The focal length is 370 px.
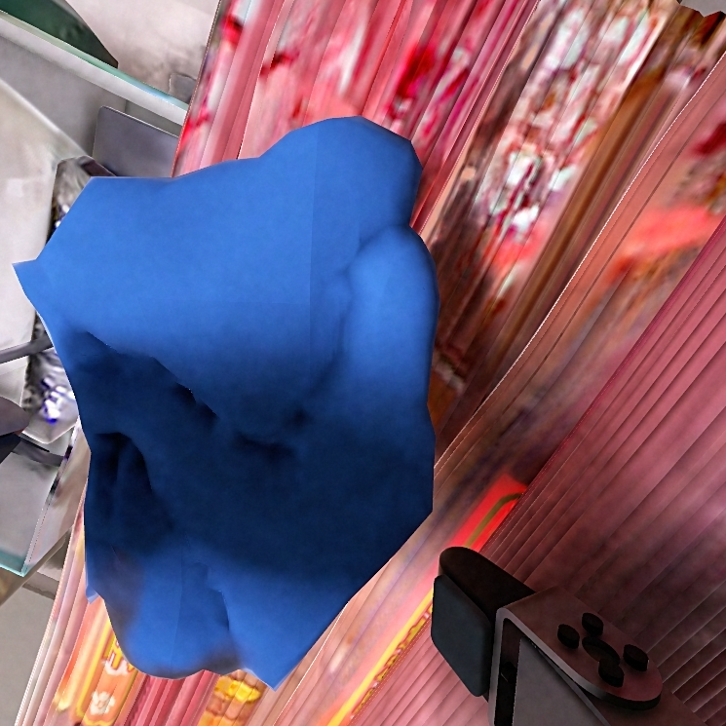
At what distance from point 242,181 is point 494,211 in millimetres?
124

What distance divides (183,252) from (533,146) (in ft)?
0.502

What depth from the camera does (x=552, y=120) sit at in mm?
155

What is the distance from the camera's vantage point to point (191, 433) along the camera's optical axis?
9.9 cm

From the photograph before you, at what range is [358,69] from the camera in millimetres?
102

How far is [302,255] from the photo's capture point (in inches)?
3.20

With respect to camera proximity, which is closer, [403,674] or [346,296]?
[346,296]

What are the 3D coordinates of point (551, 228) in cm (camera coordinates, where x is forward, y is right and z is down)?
(16.7, 7.9, -6.1)

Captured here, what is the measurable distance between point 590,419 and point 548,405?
16mm

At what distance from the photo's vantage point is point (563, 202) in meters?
0.164

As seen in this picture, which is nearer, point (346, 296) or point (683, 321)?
point (346, 296)

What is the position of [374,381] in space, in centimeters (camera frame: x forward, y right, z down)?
(9.8, 0.2, 0.4)

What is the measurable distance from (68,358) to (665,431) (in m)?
0.168

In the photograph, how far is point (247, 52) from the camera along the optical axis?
134mm

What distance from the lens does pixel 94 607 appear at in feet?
0.550

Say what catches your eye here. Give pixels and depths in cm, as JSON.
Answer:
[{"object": "blue cloth", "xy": [199, 402], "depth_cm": 9.8}]

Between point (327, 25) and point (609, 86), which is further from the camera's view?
point (609, 86)

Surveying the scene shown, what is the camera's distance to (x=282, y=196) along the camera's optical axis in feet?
0.254
